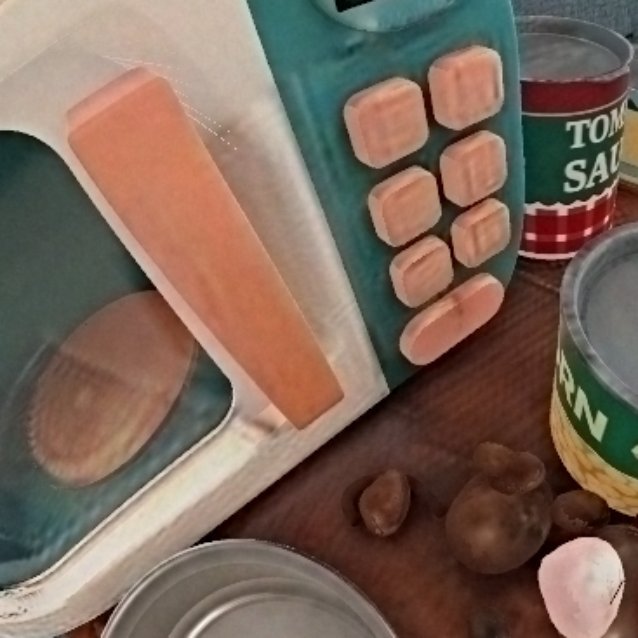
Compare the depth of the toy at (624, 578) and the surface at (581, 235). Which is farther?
The surface at (581, 235)

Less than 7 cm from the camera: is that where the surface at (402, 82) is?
No

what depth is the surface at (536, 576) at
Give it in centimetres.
11.3 cm

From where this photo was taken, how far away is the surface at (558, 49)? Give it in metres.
0.157 m

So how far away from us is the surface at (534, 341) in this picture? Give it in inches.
6.4 in

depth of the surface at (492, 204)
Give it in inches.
5.2 in

